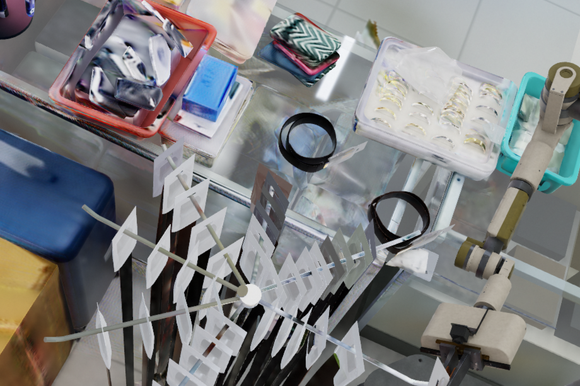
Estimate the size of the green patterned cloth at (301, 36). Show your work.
Actual span ≈ 16.6 cm
Edges: (280, 21), (329, 56)
Span in the image = √((329 − 280)² + (56 − 21)²) = 60 px
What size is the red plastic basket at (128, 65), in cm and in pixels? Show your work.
Actual span ≈ 35.9 cm
Edges: (94, 124), (167, 7)
Span in the image = √((167 − 94)² + (124 − 7)²) = 138 px
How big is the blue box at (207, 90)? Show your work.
Actual span ≈ 15.3 cm
Edges: (196, 115), (222, 60)
Span in the image = √((222 − 196)² + (115 − 60)²) = 61 px
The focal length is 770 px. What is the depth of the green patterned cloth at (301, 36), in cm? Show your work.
Distance from the camera = focal length × actual span ÷ span in the image = 770 × 16.6 ÷ 60 = 213.0 cm
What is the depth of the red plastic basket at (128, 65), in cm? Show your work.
Distance from the camera = focal length × actual span ÷ span in the image = 770 × 35.9 ÷ 138 = 200.3 cm
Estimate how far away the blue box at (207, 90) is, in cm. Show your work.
Distance from the camera = focal length × actual span ÷ span in the image = 770 × 15.3 ÷ 61 = 193.1 cm
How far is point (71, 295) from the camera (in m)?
2.251
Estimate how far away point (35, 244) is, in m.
1.992
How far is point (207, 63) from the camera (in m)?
1.910
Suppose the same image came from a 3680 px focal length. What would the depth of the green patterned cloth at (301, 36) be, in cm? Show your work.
Distance from the camera = focal length × actual span ÷ span in the image = 3680 × 16.6 ÷ 60 = 1018.1 cm
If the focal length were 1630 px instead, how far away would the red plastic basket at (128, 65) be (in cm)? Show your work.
Distance from the camera = focal length × actual span ÷ span in the image = 1630 × 35.9 ÷ 138 = 424.0 cm
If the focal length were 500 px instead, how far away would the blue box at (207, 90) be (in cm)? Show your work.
Distance from the camera = focal length × actual span ÷ span in the image = 500 × 15.3 ÷ 61 = 125.4 cm
